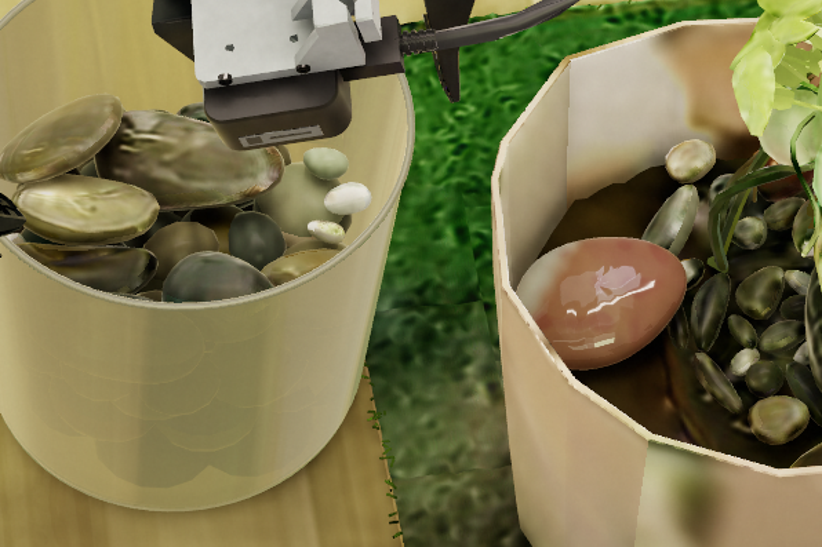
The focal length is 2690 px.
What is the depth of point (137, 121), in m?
1.059
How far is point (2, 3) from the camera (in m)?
1.218
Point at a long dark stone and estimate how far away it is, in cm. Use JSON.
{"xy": [715, 290], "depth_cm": 101.2}
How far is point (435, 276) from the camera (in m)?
1.140
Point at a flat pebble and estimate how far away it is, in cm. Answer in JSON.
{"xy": [66, 194], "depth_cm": 101.9}
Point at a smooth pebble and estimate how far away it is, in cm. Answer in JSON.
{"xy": [600, 299], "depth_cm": 99.5}
